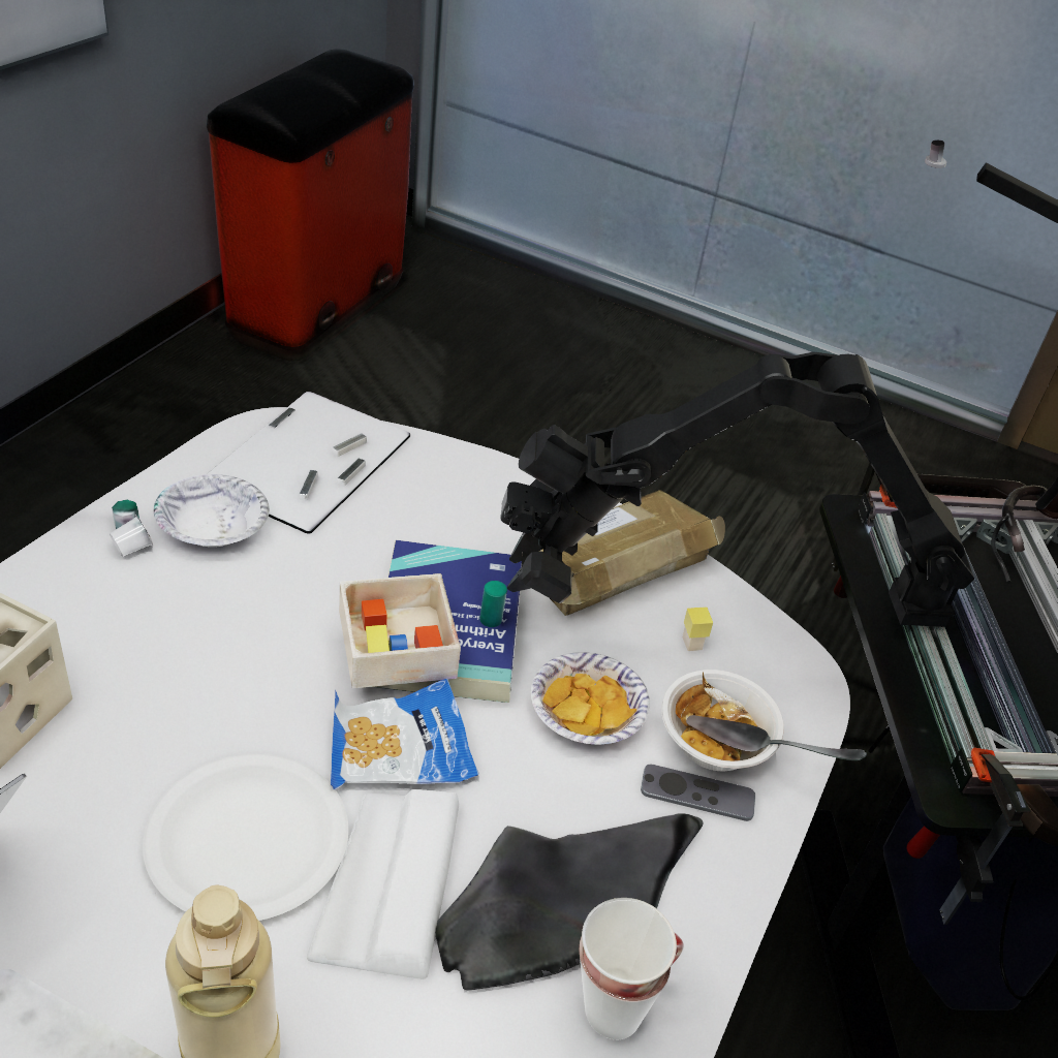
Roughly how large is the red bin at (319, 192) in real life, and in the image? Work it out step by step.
Actual size ≈ 82.5 cm
Opposite edges: (296, 360), (312, 59)
Size in the image = √((312 - 296)² + (360 - 59)²) = 301 px
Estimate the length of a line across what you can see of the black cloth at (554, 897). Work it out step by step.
Actual size ≈ 26.4 cm
Opposite edges: (441, 915), (667, 880)
Size in the image = √((667 - 441)² + (915 - 880)²) = 229 px
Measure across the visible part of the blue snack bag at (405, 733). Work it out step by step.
Actual size ≈ 16.0 cm
Opposite edges: (332, 737), (464, 730)
Size in the image = √((464 - 332)² + (737 - 730)²) = 132 px
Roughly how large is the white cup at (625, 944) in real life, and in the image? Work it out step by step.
Actual size ≈ 9.0 cm
Opposite edges: (588, 914), (662, 974)
Size in the image = √((662 - 588)² + (974 - 914)²) = 95 px
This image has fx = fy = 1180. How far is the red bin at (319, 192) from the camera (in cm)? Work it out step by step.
Distance from the camera = focal length · actual size / size in the image = 1180 · 82.5 / 301 = 323.4 cm
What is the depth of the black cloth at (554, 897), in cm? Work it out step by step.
Distance from the camera = focal length · actual size / size in the image = 1180 · 26.4 / 229 = 136.0 cm
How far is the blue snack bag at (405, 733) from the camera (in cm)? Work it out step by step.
Distance from the camera = focal length · actual size / size in the image = 1180 · 16.0 / 132 = 143.0 cm
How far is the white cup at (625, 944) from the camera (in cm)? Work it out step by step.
Distance from the camera = focal length · actual size / size in the image = 1180 · 9.0 / 95 = 111.8 cm
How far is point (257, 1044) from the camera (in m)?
1.08
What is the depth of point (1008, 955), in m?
1.73
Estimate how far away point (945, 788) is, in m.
1.39
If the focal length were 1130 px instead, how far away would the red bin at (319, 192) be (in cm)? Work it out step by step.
Distance from the camera = focal length · actual size / size in the image = 1130 · 82.5 / 301 = 309.7 cm
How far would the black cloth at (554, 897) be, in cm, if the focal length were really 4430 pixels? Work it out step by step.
Distance from the camera = focal length · actual size / size in the image = 4430 · 26.4 / 229 = 510.7 cm
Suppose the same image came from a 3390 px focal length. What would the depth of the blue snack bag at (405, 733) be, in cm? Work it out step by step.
Distance from the camera = focal length · actual size / size in the image = 3390 · 16.0 / 132 = 410.9 cm
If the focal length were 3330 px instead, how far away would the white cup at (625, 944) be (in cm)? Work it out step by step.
Distance from the camera = focal length · actual size / size in the image = 3330 · 9.0 / 95 = 315.5 cm
